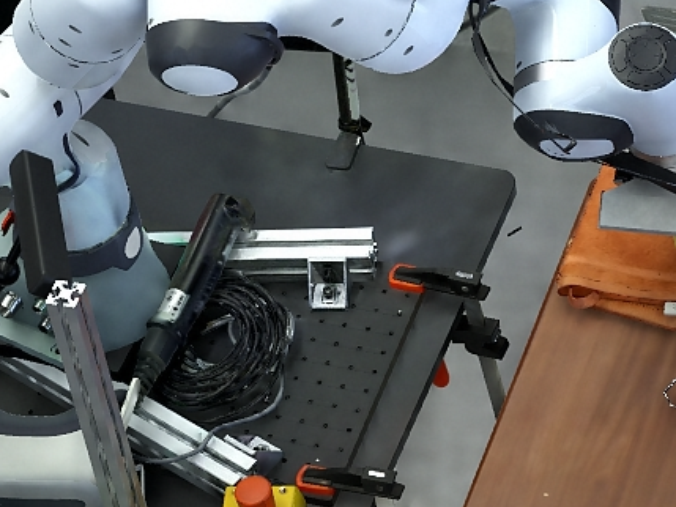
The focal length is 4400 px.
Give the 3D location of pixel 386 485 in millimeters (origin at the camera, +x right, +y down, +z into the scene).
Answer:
(48, 227, 4291)

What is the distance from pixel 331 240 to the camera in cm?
449.3

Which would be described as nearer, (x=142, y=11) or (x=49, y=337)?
(x=142, y=11)

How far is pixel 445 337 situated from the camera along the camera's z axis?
4.45 m

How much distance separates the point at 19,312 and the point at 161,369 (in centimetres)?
15.8

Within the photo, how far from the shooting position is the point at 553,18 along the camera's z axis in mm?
4126

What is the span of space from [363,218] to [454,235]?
0.336 feet

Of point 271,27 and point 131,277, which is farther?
point 131,277

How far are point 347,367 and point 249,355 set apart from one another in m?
0.10

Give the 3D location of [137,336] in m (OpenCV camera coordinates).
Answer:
(-0.201, 0.083, 4.424)

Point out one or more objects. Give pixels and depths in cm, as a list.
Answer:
- black cylinder (188,276): 444.4 cm

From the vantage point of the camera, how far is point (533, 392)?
170.57 inches

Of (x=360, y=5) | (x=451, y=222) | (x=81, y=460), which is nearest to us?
(x=360, y=5)

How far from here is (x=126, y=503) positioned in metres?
4.14

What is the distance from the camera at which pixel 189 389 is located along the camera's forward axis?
4415mm

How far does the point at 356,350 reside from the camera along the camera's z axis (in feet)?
14.58

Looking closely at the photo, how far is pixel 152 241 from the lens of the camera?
14.795 feet

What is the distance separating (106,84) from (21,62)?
90 millimetres
